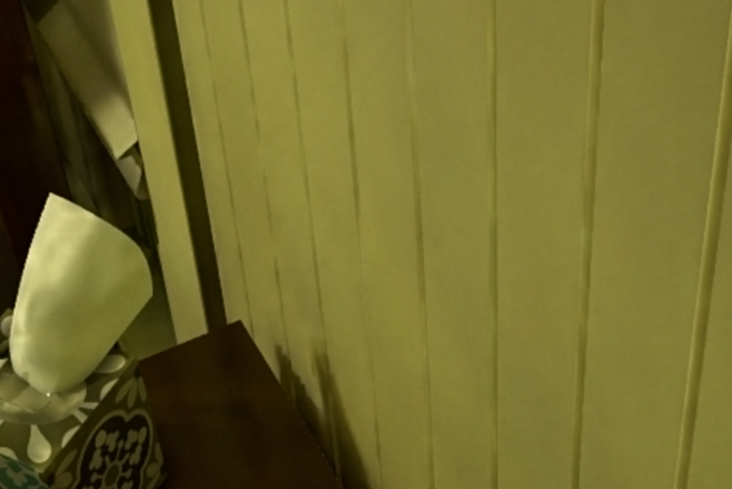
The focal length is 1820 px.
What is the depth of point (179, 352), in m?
1.389
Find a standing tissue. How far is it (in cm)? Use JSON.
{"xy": [76, 261], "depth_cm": 119.7}
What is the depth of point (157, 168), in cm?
150.5
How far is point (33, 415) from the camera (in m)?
1.202
